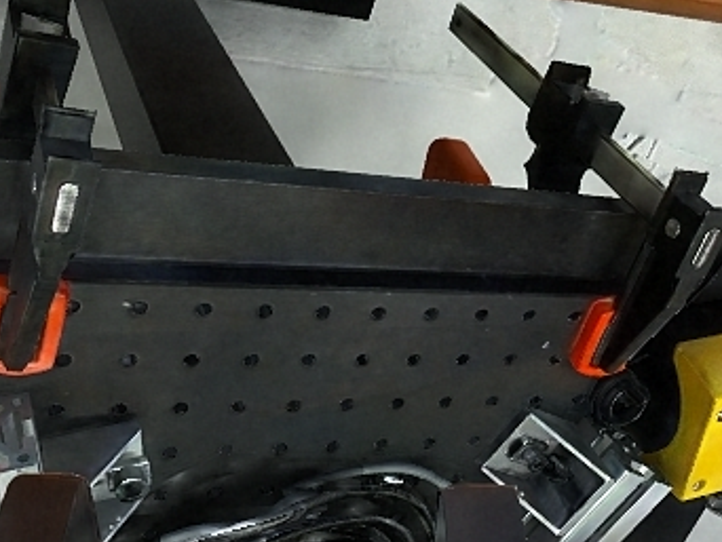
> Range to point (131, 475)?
0.393 metres, roughly.
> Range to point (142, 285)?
0.364 metres, roughly.
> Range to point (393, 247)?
0.412 metres, roughly.
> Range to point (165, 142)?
0.554 metres, roughly.
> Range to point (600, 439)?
0.492 metres, roughly.
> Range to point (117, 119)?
0.659 metres, roughly.
